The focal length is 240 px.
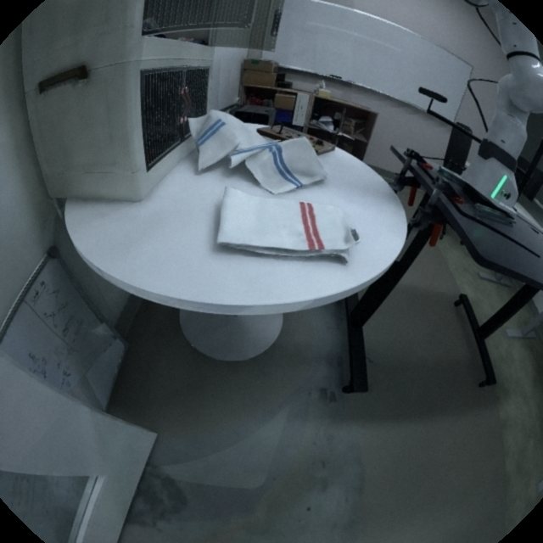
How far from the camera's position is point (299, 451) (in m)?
0.749

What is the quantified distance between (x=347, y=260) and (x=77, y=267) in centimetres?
76.4

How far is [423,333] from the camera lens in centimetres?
120.9

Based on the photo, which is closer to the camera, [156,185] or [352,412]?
[156,185]

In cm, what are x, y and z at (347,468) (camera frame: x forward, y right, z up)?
(70.6, 29.9, -77.7)

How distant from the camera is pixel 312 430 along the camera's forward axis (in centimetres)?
81.4

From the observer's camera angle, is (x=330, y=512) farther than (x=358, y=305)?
No

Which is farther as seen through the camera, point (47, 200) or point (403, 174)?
point (403, 174)

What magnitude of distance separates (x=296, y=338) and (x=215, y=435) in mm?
568

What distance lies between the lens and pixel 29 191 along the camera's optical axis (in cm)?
34.6

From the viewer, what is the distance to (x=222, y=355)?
0.979m

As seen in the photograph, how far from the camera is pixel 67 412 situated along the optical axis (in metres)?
0.259

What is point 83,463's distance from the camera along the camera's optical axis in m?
0.281

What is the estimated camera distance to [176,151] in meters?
0.520

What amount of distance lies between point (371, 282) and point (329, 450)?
78.4 cm

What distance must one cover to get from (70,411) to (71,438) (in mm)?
65

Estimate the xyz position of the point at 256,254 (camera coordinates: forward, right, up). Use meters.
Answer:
(0.365, -0.022, 0.025)
